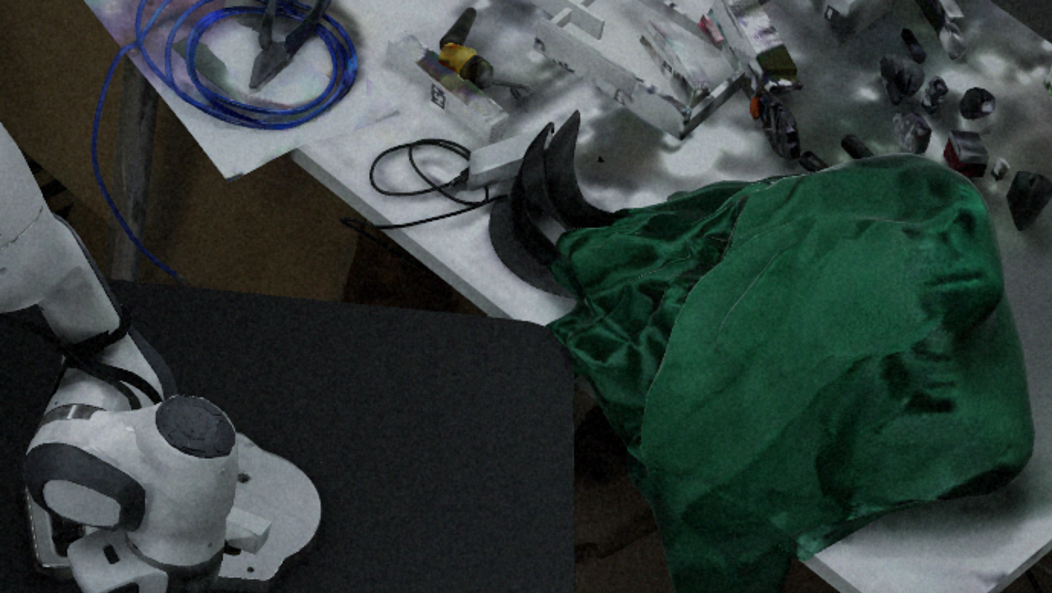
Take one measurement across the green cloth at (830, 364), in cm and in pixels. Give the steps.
True size: about 42.1 cm
Opposite edges: (626, 457), (1004, 286)
Size in pixels = sqrt((1004 - 626)^2 + (457 - 286)^2) = 415 px
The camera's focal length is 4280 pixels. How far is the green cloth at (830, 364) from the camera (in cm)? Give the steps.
Distance = focal length * true size / size in pixels = 4280 * 42.1 / 415 = 434.2 cm
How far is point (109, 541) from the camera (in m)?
3.680
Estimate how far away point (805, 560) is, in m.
4.304
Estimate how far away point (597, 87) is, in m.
4.712
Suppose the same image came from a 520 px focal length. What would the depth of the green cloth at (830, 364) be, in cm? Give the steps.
Distance = focal length * true size / size in pixels = 520 * 42.1 / 415 = 52.8 cm
